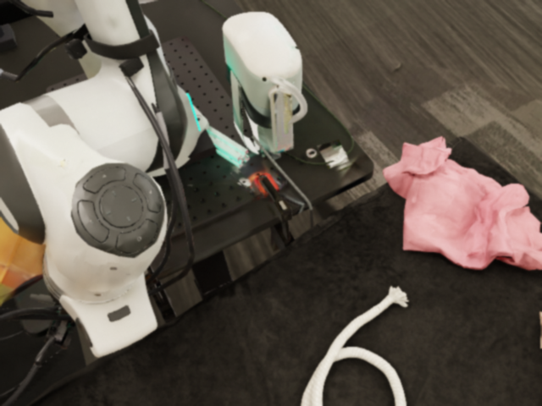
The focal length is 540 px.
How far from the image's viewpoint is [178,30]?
116.3 centimetres

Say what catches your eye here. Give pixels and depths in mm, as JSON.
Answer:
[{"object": "white rope", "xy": [334, 352], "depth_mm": 705}, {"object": "pink cloth", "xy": [494, 211], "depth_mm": 784}, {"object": "white rounded equipment", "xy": [262, 101], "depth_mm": 775}]

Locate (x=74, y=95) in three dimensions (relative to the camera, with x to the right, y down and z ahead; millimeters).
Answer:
(-164, -90, 448)

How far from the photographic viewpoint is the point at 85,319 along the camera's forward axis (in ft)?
1.612

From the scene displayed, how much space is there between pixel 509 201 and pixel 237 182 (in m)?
0.414

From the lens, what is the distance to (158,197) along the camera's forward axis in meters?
0.413

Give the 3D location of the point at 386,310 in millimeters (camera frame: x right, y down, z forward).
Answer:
(163, 152, 760)

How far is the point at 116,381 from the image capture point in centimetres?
72.6

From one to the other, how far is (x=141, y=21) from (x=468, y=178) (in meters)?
0.560

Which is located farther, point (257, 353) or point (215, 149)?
point (215, 149)

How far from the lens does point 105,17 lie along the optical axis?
43.2 cm

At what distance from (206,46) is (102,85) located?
69.7 centimetres

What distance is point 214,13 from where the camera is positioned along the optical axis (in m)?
1.186

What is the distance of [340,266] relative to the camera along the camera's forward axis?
80.7 centimetres

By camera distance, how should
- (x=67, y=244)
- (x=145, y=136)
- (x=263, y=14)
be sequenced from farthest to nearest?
(x=263, y=14)
(x=145, y=136)
(x=67, y=244)

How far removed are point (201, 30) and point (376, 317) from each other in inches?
28.55

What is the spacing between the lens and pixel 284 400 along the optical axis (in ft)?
2.281

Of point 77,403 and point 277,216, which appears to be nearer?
point 77,403
